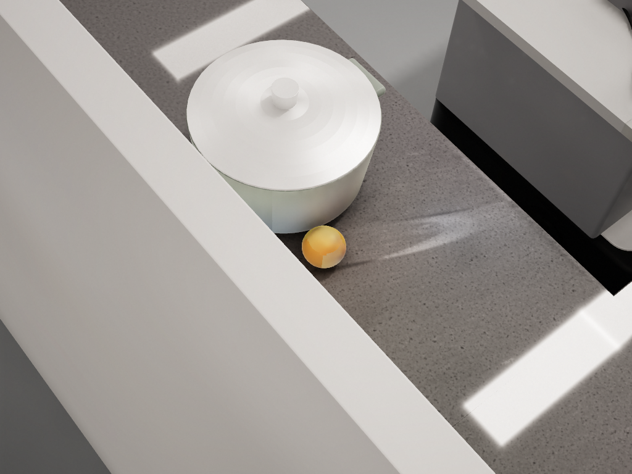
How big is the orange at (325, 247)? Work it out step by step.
True size ≈ 5.9 cm
Opposite edges: (301, 247), (346, 247)
Size in the image = 346 - 301 = 45 px
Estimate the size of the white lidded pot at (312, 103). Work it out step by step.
True size ≈ 25.5 cm
Opposite edges: (187, 115), (380, 115)
Size in the image = 380 - 187 = 193 px
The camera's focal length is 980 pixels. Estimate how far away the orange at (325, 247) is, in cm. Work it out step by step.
Distance from the camera = focal length × true size / size in the image = 980 × 5.9 / 45 = 128.5 cm
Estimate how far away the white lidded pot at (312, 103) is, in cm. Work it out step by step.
Distance from the camera = focal length × true size / size in the image = 980 × 25.5 / 193 = 129.5 cm
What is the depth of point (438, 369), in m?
1.252
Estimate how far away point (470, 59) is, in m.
2.092
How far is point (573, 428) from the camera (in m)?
1.217
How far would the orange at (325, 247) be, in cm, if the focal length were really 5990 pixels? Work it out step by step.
Distance from the camera = focal length × true size / size in the image = 5990 × 5.9 / 45 = 785.4 cm
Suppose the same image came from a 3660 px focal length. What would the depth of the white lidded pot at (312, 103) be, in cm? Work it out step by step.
Distance from the camera = focal length × true size / size in the image = 3660 × 25.5 / 193 = 483.6 cm
